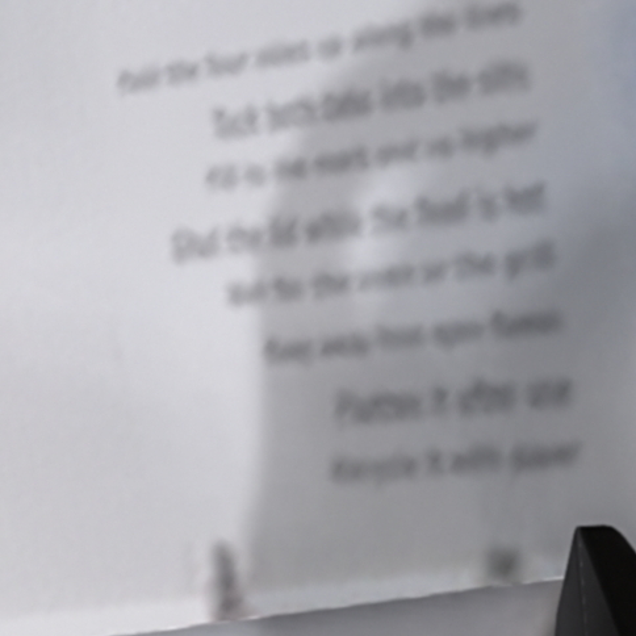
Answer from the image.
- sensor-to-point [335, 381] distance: 156 mm.
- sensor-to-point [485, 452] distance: 149 mm.
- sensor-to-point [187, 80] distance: 170 mm.
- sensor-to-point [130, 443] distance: 163 mm.
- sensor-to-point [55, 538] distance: 163 mm.
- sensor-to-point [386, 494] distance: 152 mm.
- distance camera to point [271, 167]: 164 mm.
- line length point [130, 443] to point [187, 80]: 43 mm.
